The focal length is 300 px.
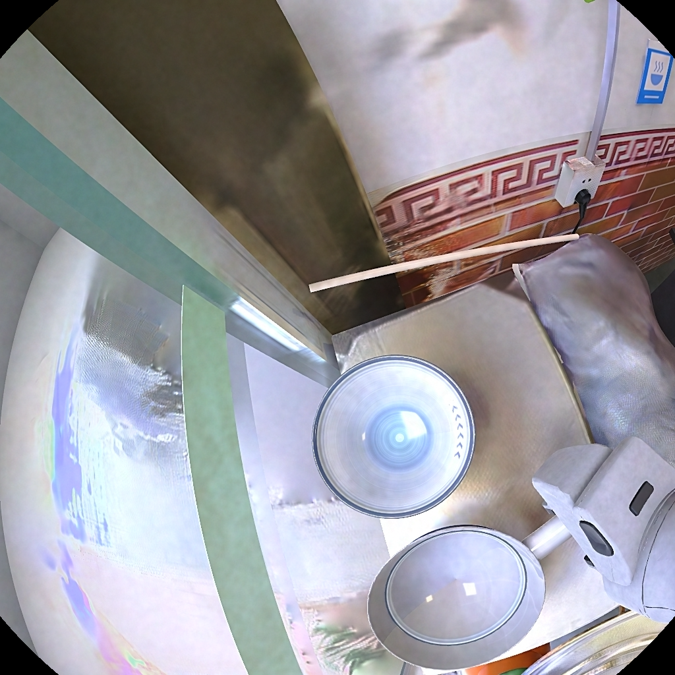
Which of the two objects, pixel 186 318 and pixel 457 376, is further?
pixel 457 376

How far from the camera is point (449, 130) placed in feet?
0.948

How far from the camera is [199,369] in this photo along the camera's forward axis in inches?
10.14

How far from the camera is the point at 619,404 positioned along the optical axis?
345 mm

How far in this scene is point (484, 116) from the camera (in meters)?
0.270

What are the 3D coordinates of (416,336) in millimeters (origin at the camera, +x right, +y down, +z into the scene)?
(130, -2, 482)

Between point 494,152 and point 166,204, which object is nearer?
point 166,204

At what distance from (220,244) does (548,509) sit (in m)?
0.450

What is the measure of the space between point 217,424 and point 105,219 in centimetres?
20.5

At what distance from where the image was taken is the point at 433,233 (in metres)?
0.462

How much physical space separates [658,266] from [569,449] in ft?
5.670

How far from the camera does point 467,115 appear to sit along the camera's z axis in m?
0.269

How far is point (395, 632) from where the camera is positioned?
0.801ft

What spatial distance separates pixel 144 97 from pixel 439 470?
508 mm

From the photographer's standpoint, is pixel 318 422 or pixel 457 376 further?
pixel 457 376

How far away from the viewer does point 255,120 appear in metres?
0.236

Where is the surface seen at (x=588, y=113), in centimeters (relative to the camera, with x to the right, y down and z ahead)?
(37.7, -33.7, 24.8)

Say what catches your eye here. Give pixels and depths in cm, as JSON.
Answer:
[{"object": "white wall socket", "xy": [575, 182], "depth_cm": 34.7}, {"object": "large ladle", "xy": [477, 596], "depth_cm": 26.7}]
